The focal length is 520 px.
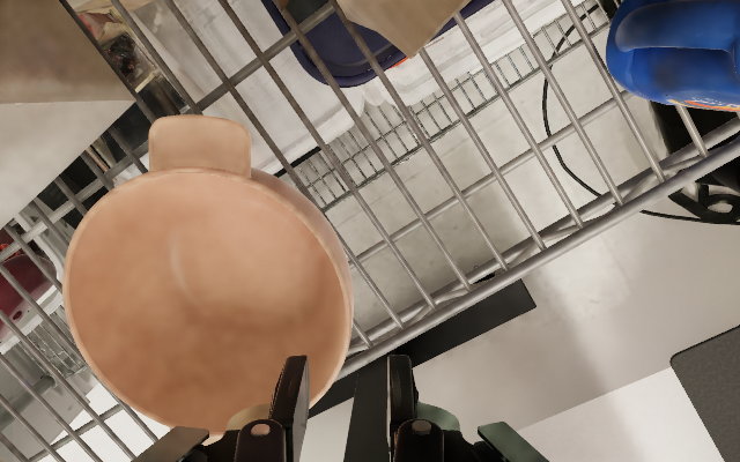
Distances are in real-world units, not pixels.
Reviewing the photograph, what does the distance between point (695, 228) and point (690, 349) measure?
252 mm

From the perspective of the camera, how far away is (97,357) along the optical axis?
226mm

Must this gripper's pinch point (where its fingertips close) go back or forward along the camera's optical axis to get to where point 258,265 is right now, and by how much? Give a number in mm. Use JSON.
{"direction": "forward", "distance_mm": 76}

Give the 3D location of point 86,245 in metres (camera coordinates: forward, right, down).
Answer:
(0.215, -0.117, 0.006)

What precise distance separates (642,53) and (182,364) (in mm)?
243

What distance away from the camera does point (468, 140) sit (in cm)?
95.9

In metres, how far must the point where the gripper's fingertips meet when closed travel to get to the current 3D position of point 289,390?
0.031

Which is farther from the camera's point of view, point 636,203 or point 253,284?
point 253,284

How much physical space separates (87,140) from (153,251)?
0.192 feet

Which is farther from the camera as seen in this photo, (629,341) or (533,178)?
(629,341)

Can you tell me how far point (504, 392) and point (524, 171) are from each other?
1.550 feet

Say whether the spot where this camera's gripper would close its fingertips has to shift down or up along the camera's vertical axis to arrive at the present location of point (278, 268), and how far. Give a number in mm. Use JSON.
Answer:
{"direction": "up", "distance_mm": 34}

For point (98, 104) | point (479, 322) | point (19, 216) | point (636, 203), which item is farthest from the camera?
point (479, 322)

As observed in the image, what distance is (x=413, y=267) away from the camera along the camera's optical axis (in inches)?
40.97

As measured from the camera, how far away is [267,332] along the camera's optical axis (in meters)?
0.269

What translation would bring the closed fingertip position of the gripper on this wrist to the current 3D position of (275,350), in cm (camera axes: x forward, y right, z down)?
(8.0, -4.0, 0.8)

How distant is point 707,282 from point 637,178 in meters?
0.917

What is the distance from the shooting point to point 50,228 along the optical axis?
0.870 feet

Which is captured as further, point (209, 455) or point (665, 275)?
point (665, 275)

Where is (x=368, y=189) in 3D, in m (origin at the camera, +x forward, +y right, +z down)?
(1.001, -0.003, -0.078)

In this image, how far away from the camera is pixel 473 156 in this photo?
96.7 cm

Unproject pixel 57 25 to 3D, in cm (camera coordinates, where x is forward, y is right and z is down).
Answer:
(21.7, -13.0, -8.5)

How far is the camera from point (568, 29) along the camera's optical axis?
892 mm

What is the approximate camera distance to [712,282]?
3.296 feet

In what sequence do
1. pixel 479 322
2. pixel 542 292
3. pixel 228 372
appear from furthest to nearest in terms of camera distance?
pixel 542 292
pixel 479 322
pixel 228 372

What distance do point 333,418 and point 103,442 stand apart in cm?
55.4

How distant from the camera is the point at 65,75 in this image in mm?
202
